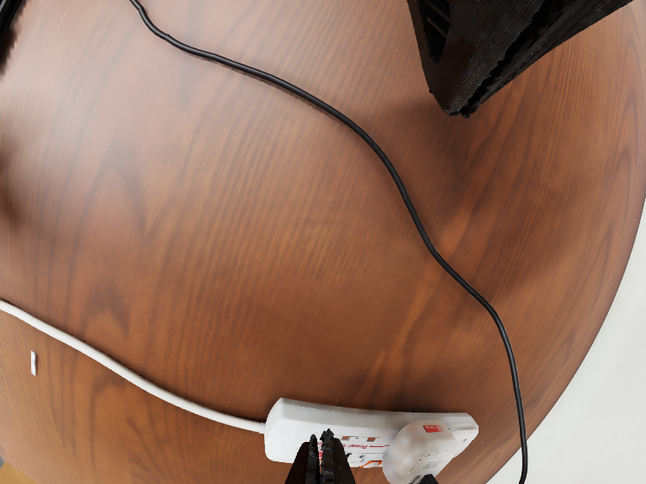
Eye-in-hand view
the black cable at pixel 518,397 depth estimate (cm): 13.5
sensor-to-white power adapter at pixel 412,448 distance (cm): 17.3
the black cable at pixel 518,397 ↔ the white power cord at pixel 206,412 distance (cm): 22.0
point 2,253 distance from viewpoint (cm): 13.7
